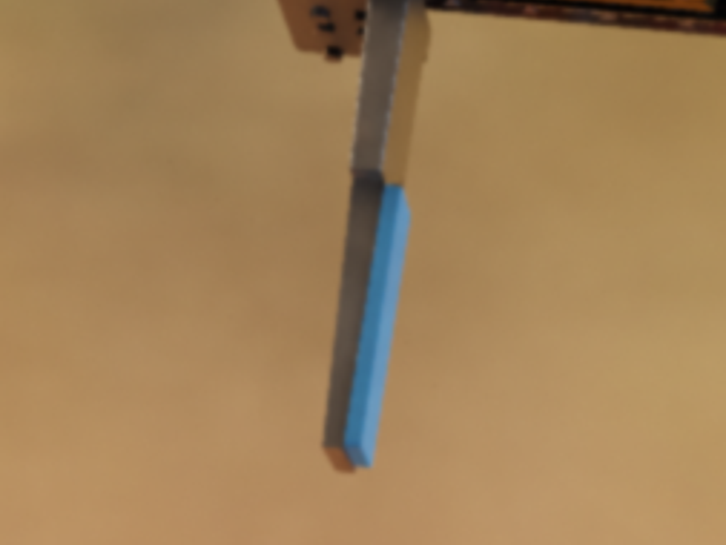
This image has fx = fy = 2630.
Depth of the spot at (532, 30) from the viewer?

about 788 mm

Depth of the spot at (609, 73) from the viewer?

about 769 mm

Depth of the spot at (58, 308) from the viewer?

about 703 mm

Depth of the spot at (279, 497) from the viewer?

about 642 mm

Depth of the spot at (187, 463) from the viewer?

about 654 mm

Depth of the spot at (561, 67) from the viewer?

about 772 mm

